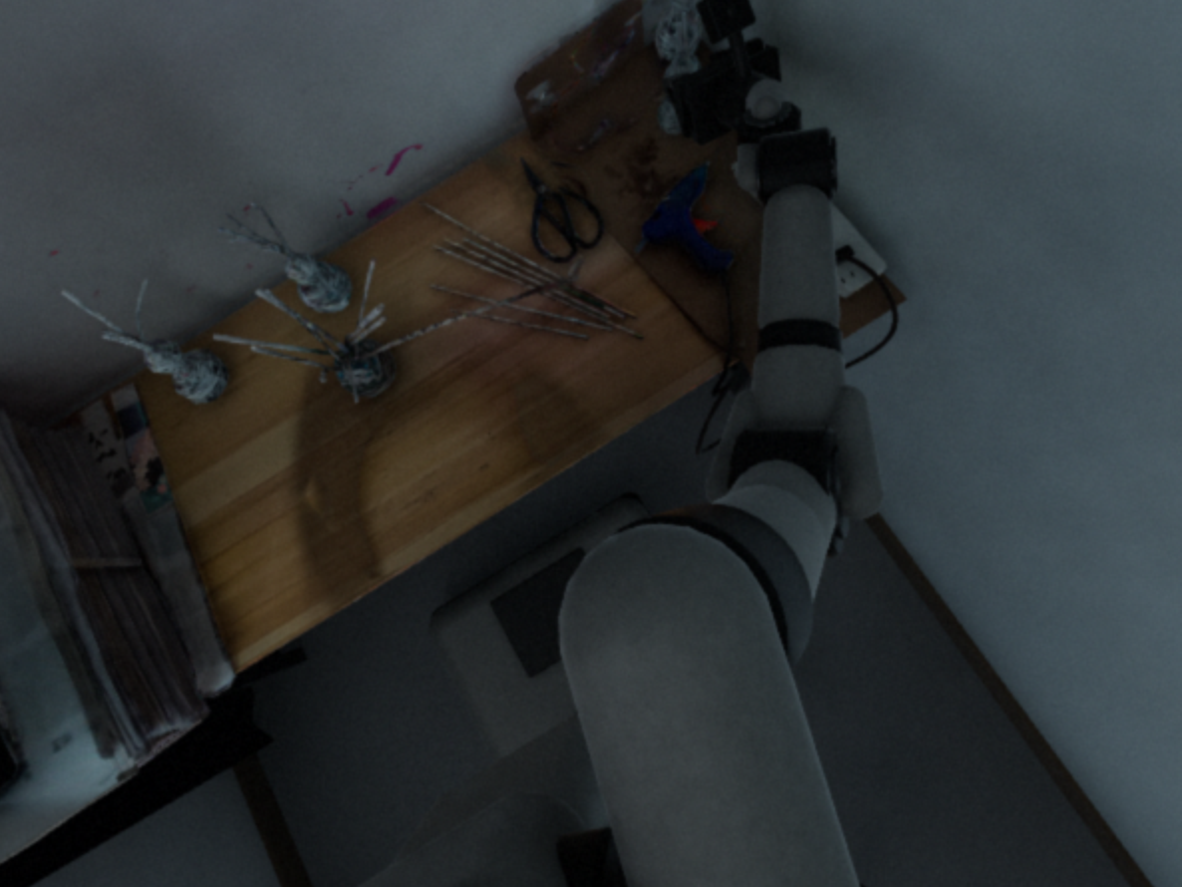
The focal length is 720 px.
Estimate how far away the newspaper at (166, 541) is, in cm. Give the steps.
Physical size ≈ 38.6 cm
Endpoints: (93, 404), (235, 670)
Size in pixels = √((235 − 93)² + (670 − 404)²) = 302 px
Distance = focal length × physical size / size in pixels = 720 × 38.6 / 302 = 92.0 cm
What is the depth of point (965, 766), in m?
1.326
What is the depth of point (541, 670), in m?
1.285
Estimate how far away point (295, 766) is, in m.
1.502
